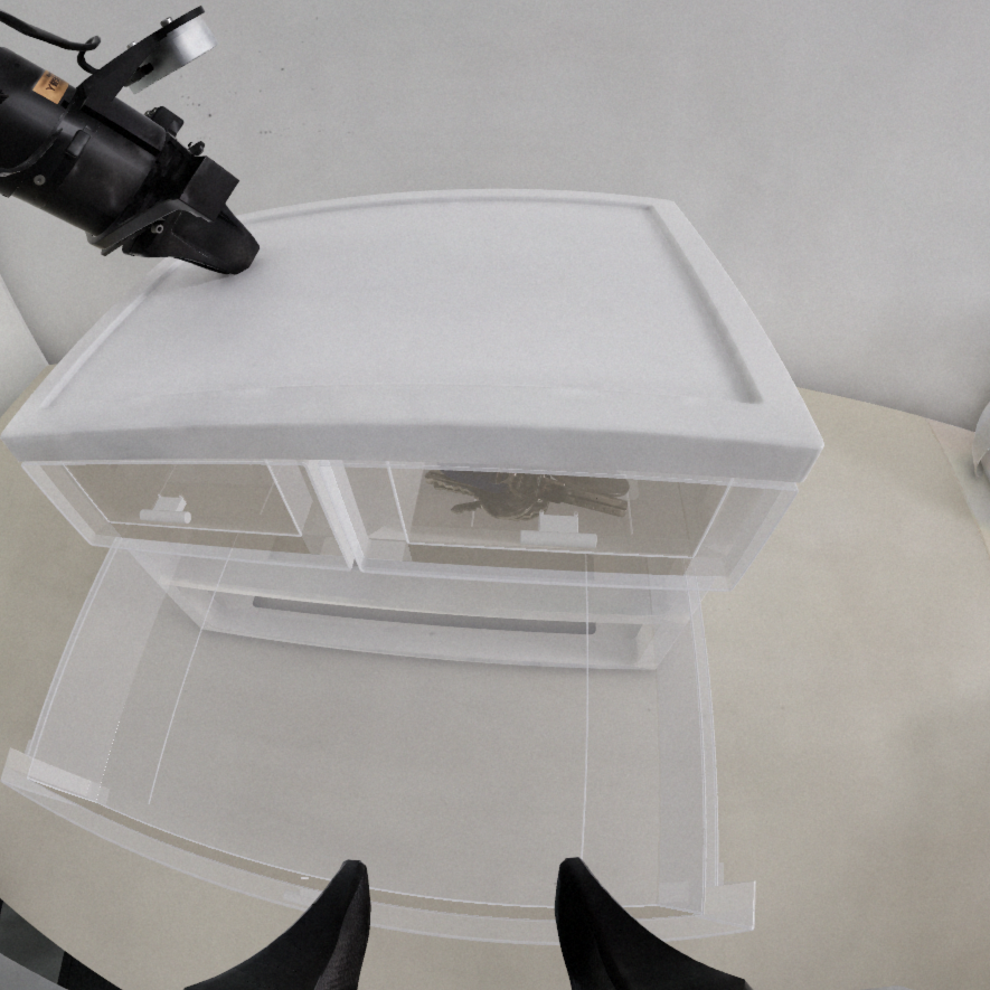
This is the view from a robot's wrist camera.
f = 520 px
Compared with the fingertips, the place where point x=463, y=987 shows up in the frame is lower.
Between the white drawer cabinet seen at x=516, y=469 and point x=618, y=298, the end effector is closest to the white drawer cabinet.
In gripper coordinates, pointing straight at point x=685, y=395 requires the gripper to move up.
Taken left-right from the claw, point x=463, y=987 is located 0.2cm right.
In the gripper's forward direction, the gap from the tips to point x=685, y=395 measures 5.2cm.
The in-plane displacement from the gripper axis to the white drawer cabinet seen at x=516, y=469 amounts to 1.7cm right and 11.2cm up.
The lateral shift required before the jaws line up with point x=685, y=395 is 7.5cm right.
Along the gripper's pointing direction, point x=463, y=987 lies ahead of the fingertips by 8.8cm.
